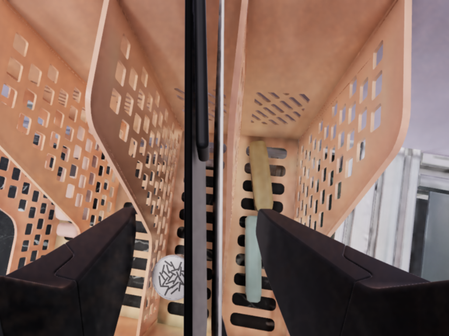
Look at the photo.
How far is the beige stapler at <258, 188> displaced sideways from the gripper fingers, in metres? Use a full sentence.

The lateral shift required before the jaws line up with the beige stapler at <258, 188> is 0.097 m to the right.

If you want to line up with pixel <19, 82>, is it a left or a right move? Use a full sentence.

With the gripper as reference, pixel <19, 82> sits to the left.

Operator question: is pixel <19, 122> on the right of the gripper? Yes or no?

No.

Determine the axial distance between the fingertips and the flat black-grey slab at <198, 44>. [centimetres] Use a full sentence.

The remaining forward travel before the fingers are even with the flat black-grey slab at <198, 44> is 3.6 cm.

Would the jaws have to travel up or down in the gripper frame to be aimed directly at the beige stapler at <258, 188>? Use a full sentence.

In gripper coordinates, pointing straight at the beige stapler at <258, 188> requires the gripper to move down.

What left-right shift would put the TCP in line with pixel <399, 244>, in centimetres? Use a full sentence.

In the left-right direction, pixel <399, 244> is displaced from the claw by 27.4 cm to the right.

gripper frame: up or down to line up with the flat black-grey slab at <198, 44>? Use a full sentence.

In the end effector's frame, the vertical direction toward the flat black-grey slab at <198, 44> is up.

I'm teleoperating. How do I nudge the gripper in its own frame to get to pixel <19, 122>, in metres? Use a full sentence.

In the tool frame, the offset from the fingertips to pixel <19, 122> is 0.181 m to the left, 0.014 m down and 0.255 m forward.

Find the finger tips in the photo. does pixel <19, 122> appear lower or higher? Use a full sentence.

Pixel <19, 122> is higher in the photo.

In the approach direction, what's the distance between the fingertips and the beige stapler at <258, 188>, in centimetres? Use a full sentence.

The beige stapler at <258, 188> lies ahead of the gripper tips, along the gripper axis, by 26.0 cm.

